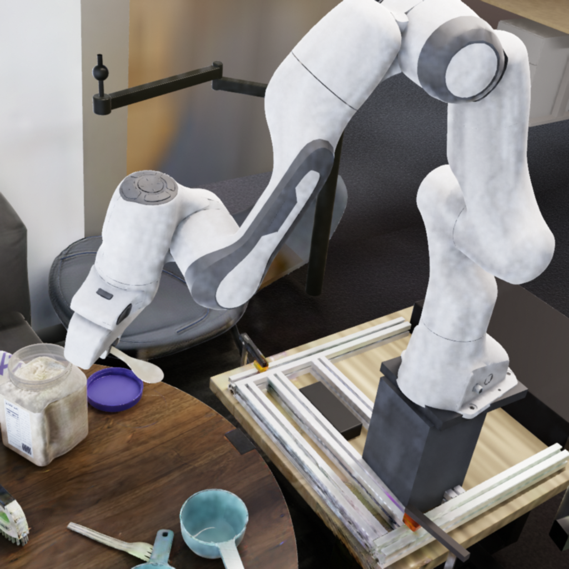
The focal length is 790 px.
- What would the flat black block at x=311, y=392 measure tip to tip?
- 0.154 metres
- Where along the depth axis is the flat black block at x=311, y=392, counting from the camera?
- 1.689 metres
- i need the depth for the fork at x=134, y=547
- 1.059 metres
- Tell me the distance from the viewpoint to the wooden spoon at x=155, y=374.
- 1.158 metres
